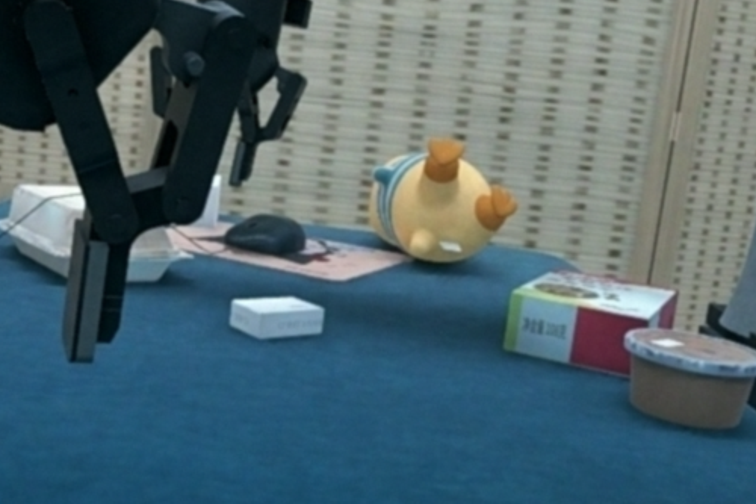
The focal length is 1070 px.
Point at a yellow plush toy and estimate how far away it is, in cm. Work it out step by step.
Pixel: (419, 199)
Opposite edges: (392, 243), (472, 166)
Span in the image = sqrt((472 - 392)^2 + (243 - 166)^2) = 111 px
Physical span ≈ 12.3 cm
Depth = focal length * physical span / span in the image = 1070 * 12.3 / 111 = 118.6 cm
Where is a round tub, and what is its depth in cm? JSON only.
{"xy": [690, 391], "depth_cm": 68.1}
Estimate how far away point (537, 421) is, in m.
0.667
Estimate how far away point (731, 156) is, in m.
1.742
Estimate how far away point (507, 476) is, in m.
0.567
